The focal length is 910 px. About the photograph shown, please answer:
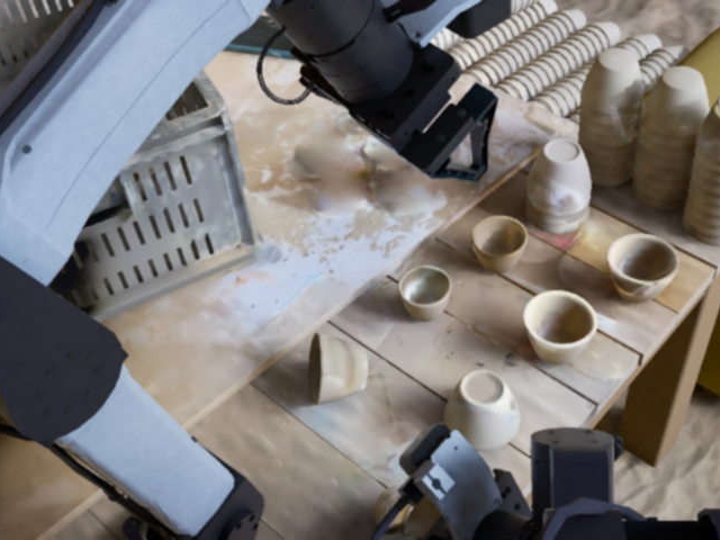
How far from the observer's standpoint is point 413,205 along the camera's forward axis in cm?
102.7

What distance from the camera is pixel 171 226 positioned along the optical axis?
1.033m

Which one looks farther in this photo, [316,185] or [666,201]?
[316,185]

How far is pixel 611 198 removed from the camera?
102.4 cm

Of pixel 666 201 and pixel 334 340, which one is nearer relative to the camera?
pixel 334 340

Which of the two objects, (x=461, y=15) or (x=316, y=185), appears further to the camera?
(x=316, y=185)

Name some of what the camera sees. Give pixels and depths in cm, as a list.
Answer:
- clay cup (476, 408): 79.7 cm

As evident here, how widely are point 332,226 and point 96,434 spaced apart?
54.1cm

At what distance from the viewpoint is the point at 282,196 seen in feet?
3.466

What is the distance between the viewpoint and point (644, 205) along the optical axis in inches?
39.80

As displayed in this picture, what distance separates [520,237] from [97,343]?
0.595m

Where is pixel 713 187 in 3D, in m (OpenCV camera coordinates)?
(0.359, -0.084, 0.911)

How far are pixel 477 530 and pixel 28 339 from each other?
39.1 cm

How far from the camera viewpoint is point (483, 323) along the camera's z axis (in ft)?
3.022

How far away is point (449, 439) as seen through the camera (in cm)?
67.5

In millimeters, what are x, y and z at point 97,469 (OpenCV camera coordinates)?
(-155, 118, 539)

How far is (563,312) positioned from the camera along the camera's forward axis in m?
0.885

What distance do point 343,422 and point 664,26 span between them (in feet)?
5.131
